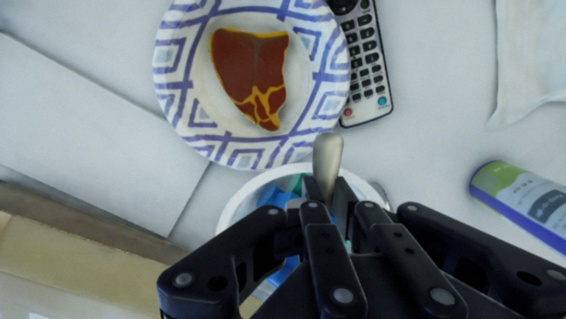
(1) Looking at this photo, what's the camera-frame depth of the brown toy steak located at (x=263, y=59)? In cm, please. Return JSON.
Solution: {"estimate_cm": 22.3}
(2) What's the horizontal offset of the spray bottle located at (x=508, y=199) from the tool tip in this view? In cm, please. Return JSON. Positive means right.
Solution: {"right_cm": 17.8}
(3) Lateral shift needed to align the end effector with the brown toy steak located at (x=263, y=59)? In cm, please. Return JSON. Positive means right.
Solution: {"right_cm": -3.8}
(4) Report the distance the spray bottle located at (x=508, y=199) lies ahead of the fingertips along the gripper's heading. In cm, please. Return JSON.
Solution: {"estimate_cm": 5.7}
